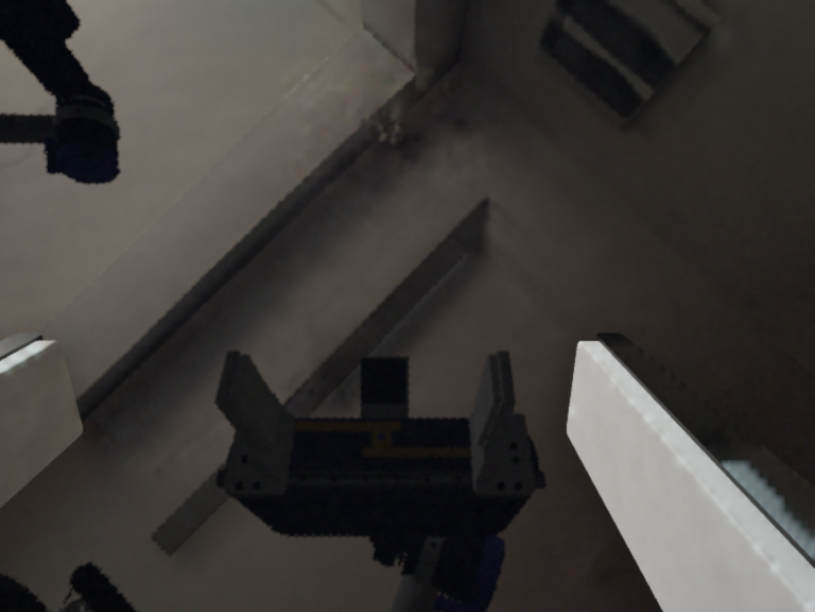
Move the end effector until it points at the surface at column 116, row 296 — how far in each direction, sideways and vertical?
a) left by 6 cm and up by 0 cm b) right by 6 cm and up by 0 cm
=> a
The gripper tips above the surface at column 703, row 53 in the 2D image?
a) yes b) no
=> b
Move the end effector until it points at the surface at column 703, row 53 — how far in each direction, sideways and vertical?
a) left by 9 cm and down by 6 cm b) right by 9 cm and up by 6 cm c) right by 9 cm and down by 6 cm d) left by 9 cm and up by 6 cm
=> b
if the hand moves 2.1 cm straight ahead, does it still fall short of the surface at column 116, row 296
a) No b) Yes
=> b
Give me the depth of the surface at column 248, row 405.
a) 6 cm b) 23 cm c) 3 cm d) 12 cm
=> d
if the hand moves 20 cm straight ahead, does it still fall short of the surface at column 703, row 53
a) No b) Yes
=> a
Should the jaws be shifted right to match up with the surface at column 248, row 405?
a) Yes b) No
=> b
